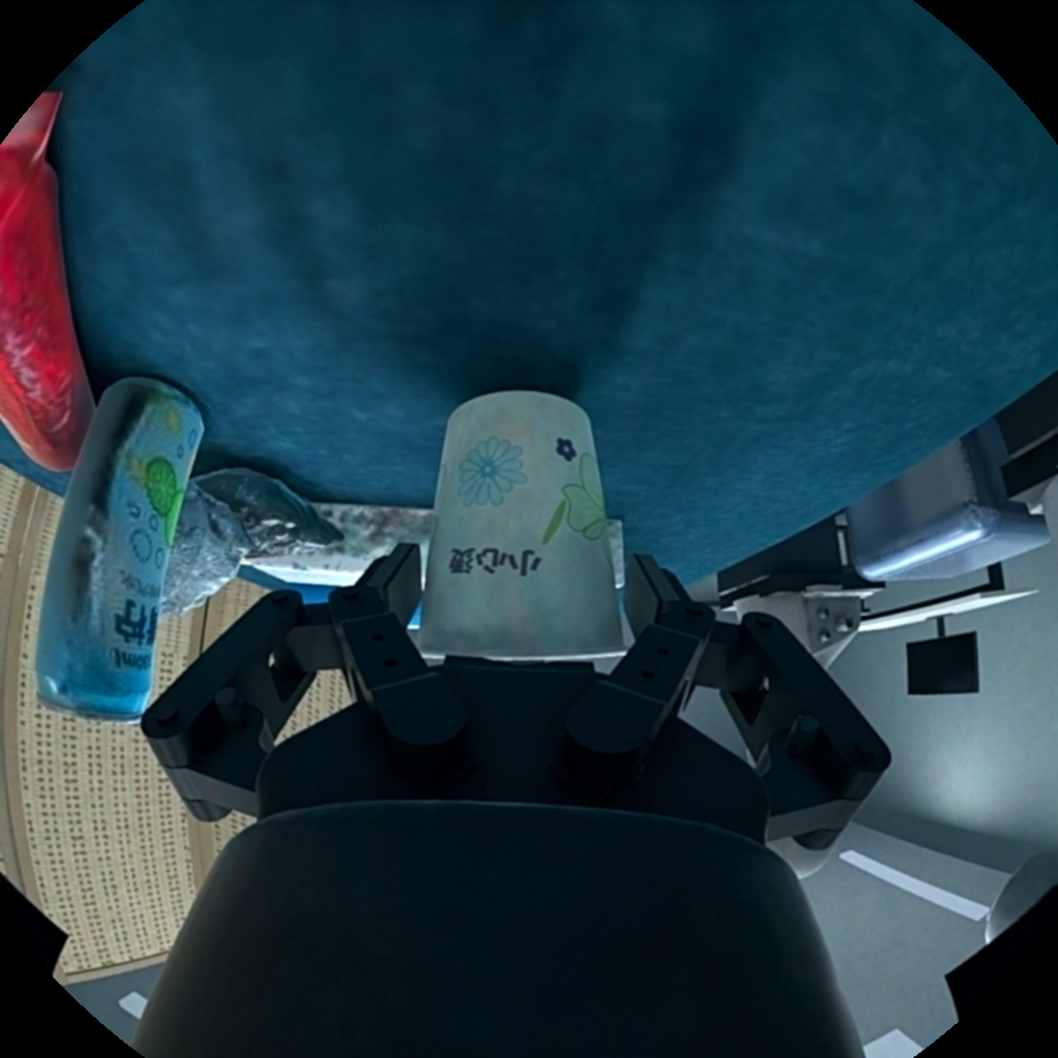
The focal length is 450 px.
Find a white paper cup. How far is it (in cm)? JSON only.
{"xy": [525, 558], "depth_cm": 12.0}
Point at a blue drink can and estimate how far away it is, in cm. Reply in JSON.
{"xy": [147, 460], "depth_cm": 13.5}
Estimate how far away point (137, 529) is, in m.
0.13
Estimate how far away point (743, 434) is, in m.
0.19
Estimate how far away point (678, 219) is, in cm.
8.9
